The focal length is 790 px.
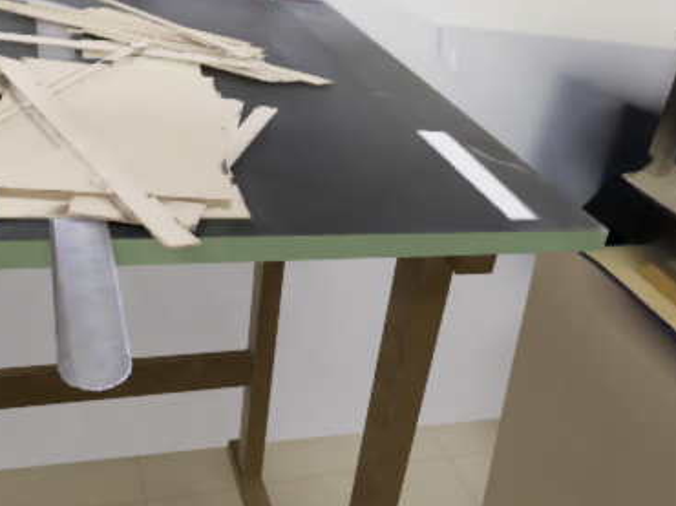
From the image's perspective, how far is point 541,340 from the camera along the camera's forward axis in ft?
3.637

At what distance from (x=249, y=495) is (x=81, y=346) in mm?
1072

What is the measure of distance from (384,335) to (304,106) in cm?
22.9

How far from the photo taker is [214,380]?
1305 millimetres

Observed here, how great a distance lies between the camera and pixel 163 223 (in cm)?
47.3

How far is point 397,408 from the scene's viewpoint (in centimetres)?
76.0

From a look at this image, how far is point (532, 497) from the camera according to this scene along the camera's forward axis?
1185mm

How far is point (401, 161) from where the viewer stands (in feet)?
2.151

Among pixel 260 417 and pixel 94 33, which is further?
pixel 260 417

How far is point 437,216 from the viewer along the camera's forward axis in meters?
0.567

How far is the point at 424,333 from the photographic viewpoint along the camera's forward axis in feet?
2.374

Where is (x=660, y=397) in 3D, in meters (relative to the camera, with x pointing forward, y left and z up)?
(0.896, -0.383, -0.171)

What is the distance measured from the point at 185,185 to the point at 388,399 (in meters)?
0.334

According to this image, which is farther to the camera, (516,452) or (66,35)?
(516,452)

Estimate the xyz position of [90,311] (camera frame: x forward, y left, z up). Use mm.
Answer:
(405, 124, -30)

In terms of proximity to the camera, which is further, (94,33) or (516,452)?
(516,452)

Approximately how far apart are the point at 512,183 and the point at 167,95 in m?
0.297

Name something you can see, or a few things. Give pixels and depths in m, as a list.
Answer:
- long steel ruler [90, 368]: 0.368 m
- large flat board [598, 441]: 1.017 m
- cardboard strip [66, 128]: 0.575 m
- white strip [519, 209]: 0.597 m
